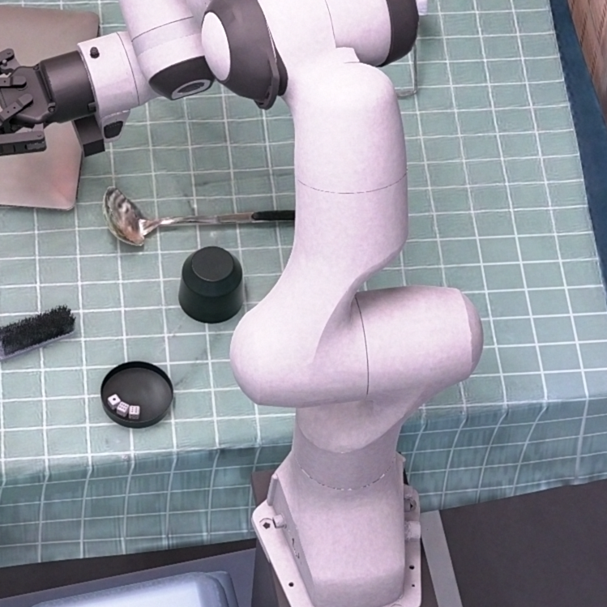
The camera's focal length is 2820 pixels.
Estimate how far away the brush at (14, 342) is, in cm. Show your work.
Physical span ≈ 3.7 cm
Edge pixels: (8, 324), (19, 355)
Span in the image = √((19 − 8)² + (355 − 324)²) = 33 px
Distance = focal length × physical span / span in the image = 2820 × 3.7 / 33 = 316.2 cm
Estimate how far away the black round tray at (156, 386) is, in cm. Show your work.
Physical span ≈ 8.2 cm
Edge pixels: (100, 394), (173, 394)
Span in the image = 173 − 100 = 73 px
Distance = focal length × physical span / span in the image = 2820 × 8.2 / 73 = 316.8 cm
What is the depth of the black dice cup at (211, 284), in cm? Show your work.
Physical span ≈ 9.1 cm
Edge pixels: (211, 246), (211, 323)
Span in the image = 323 − 246 = 77 px
Distance = focal length × physical span / span in the image = 2820 × 9.1 / 77 = 333.3 cm
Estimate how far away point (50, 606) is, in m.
3.013
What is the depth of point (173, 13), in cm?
308.5
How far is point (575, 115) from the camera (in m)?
3.469
